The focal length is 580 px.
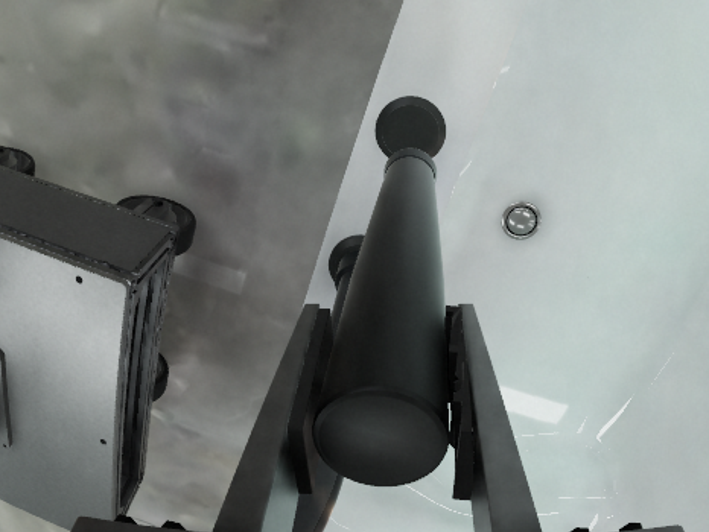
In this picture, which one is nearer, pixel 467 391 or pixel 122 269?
pixel 467 391

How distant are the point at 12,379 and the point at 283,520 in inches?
29.20

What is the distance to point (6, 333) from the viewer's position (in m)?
0.647

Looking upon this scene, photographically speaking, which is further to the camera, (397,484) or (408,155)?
(408,155)

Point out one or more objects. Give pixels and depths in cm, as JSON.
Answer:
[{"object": "hand shower", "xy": [381, 335], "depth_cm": 12.4}]

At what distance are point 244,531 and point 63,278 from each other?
2.003 feet

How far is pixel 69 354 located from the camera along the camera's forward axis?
0.650 m

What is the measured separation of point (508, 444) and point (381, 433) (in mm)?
27

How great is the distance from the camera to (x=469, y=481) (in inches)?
4.23

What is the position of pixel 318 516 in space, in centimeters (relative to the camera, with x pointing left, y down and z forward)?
(1.5, 9.8, 21.3)

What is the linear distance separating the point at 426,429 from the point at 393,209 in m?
0.100

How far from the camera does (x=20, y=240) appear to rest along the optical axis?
59.9cm

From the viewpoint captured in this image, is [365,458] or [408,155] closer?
[365,458]

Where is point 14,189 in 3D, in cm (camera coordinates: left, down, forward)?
(46.2, -10.6, 68.8)

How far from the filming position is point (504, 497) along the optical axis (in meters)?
0.086

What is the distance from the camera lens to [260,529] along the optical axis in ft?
0.272

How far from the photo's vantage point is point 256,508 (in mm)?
87

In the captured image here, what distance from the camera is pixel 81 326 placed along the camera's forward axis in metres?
0.629
